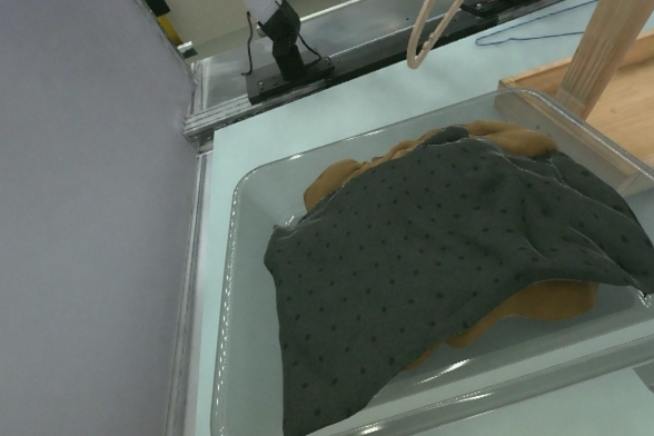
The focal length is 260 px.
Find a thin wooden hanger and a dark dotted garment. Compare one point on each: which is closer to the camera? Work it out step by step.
Thin wooden hanger: pixel (433, 39), depth ≈ 41.5 cm
Dark dotted garment: pixel (456, 224), depth ≈ 26.2 cm
Compare the depths: 26.2 < 41.5
Answer: dark dotted garment
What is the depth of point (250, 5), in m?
0.536
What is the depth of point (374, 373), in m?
0.196
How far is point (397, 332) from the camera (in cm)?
20.8
